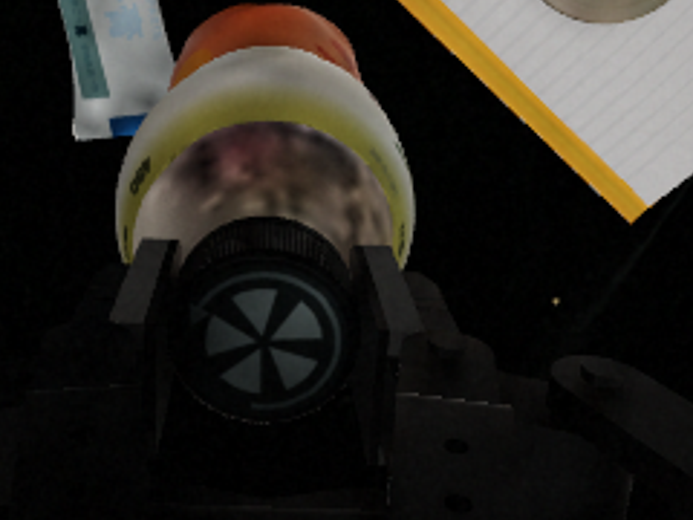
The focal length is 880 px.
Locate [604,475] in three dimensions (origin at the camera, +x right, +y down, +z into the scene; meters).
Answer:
(0.031, 0.026, 0.112)

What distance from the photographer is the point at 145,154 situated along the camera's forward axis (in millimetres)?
175

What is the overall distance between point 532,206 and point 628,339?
3.27 inches

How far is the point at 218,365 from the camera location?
0.463 feet

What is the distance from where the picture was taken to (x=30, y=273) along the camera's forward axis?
38.4cm

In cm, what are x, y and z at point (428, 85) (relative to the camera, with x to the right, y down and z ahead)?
(3.3, -7.4, 37.1)

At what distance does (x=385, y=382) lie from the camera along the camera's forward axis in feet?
0.41

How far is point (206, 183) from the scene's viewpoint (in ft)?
0.53

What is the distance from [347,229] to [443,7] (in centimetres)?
21.7

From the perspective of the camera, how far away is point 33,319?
39.3 centimetres

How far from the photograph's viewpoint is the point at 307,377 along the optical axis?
14.3cm

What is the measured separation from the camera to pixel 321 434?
16.98 inches

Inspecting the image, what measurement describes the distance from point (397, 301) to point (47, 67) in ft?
0.88

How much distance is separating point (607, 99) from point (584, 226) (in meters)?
0.06

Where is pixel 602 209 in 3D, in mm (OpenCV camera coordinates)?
(111, -23, 401)

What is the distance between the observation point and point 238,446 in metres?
0.43
